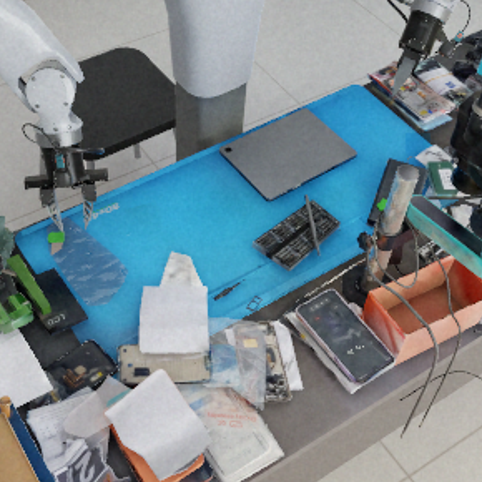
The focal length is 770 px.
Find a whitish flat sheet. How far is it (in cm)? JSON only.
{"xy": [178, 276], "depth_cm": 133.6}
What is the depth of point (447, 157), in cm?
155.9
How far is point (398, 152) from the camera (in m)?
1.57
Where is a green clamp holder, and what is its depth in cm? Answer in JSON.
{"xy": [0, 298], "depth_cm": 126.9}
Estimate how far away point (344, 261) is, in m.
1.38
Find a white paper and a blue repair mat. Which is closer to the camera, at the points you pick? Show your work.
White paper: pixel (155, 399), depth ≈ 113.4 cm
Blue repair mat: pixel (186, 215), depth ≈ 143.5 cm
Compare the depths: 113.4 < 143.5
Closer: white paper
